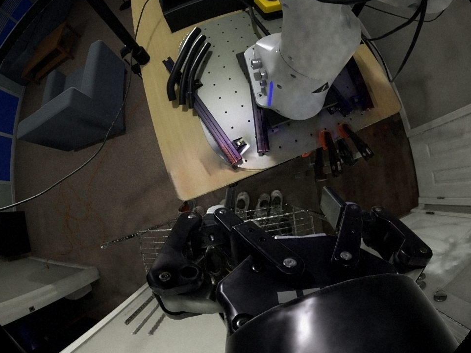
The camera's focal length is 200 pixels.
To line up with the black clamp at (362,151), the gripper must shift right.
Looking down the gripper's axis, the fingertips are behind the spot at pixel (363,93) by 29cm.
The sideways correction needed to align the end effector with the spot at pixel (349,165) is 27cm to the right.
For the TCP to aim directly at the aluminium rail at (357,80), the required in-plane correction is 27cm to the right and 17cm up.
Measured from the fingertips, the spot at pixel (216,55) is 44cm away.
